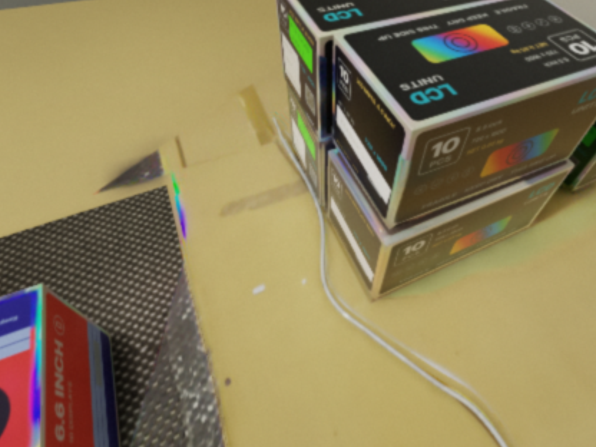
What's the camera depth reading for the product box at pixel (431, 244)? Tell me briefly.

Estimated at 11.6 in.

the depth at the black box at pixel (530, 98)? Tell me briefly.

Approximately 8.0 in.

What's the additional depth of the spot at (496, 235) compared with the spot at (510, 76)? Tell me briefly.

Around 5.4 in deeper.

